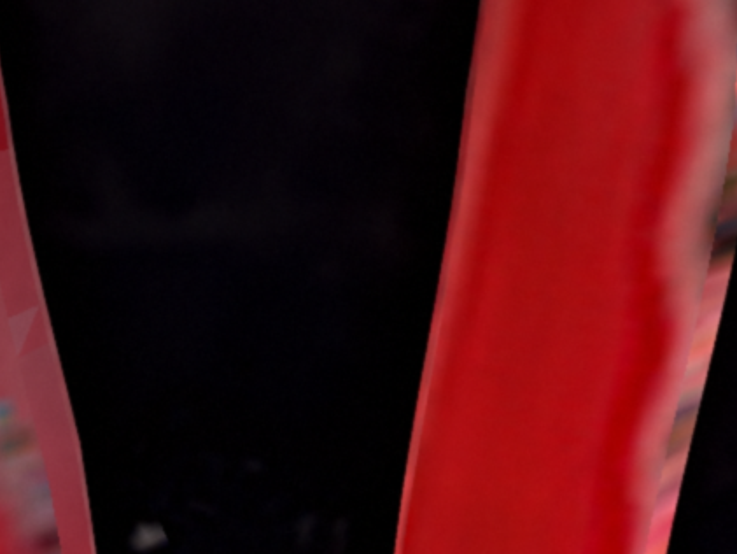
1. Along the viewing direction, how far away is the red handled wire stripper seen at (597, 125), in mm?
97 mm.
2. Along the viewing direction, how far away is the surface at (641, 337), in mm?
101 mm.
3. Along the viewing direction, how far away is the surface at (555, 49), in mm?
96 mm.
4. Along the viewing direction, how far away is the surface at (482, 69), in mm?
99 mm.
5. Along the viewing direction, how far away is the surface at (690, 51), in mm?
96 mm.
